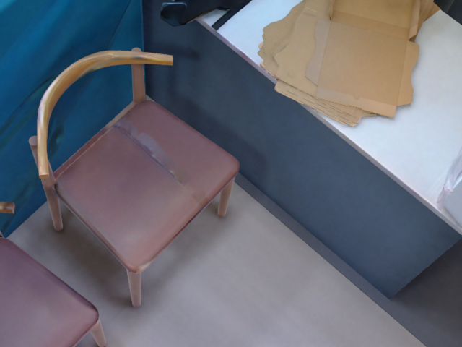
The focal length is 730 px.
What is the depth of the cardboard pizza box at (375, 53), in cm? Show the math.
True size ≈ 30.8 cm
Opposite edges: (316, 45), (417, 60)
Apparent size = √((417 - 316)² + (60 - 45)²) = 102 px
Distance = focal length × true size / apparent size = 730 × 30.8 / 102 = 220.4 cm
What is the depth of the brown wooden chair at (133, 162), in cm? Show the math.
True size ≈ 60.0 cm
Opposite edges: (52, 82), (193, 220)
Apparent size = √((193 - 52)² + (220 - 82)²) = 197 px
Distance = focal length × true size / apparent size = 730 × 60.0 / 197 = 222.3 cm
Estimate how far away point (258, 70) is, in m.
2.244
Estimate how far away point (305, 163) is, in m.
2.455
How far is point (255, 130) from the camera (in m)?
2.545
